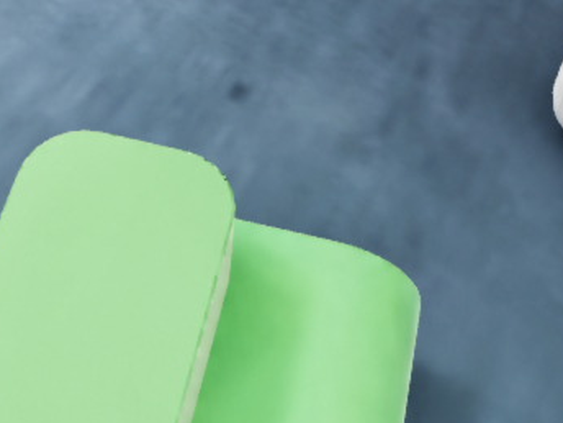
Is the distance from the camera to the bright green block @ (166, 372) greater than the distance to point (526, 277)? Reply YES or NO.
NO
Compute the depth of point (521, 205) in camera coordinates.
19 cm
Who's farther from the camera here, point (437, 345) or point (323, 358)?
point (437, 345)
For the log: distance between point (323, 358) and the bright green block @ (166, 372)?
3 cm
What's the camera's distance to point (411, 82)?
20 cm
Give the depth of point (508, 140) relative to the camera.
20 cm
